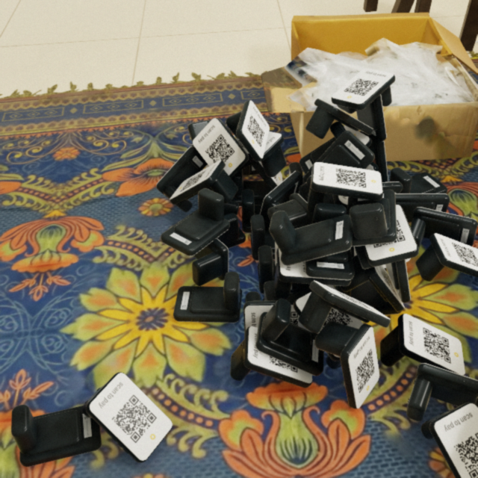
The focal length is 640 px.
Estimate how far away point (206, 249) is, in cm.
153.8
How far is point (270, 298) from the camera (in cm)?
138.9
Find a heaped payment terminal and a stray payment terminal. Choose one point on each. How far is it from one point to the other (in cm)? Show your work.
Heaped payment terminal: at (444, 353), depth ≈ 130.9 cm
Stray payment terminal: at (82, 437), depth ≈ 122.9 cm
Gap across the image ≈ 73.3 cm
Depth gap = 130.9 - 122.9 = 8.0 cm
Distance = sqrt(gap across the image^2 + depth gap^2) = sqrt(73.3^2 + 8.0^2) = 73.7 cm
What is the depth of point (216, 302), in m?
1.471
